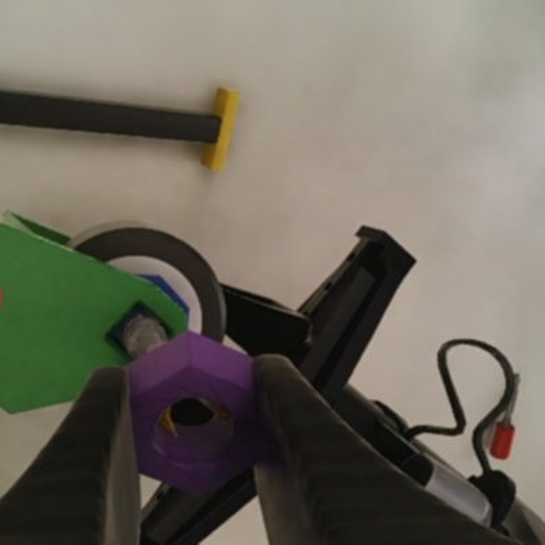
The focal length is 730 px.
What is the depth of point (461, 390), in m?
0.491
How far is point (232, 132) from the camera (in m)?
0.306
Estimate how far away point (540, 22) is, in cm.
37.3
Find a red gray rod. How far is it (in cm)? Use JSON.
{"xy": [502, 444], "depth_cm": 53.0}
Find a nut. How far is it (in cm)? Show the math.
Position in the image: (183, 457)
Opposite edges: (184, 331), (204, 491)
Size in the image = sqrt((204 - 184)^2 + (491 - 331)^2) = 161 px
Real size: about 2.6 cm
Distance = focal length * real size / size in the image = 730 * 2.6 / 161 = 11.8 cm
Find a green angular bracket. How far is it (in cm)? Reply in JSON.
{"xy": [45, 344], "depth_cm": 19.7}
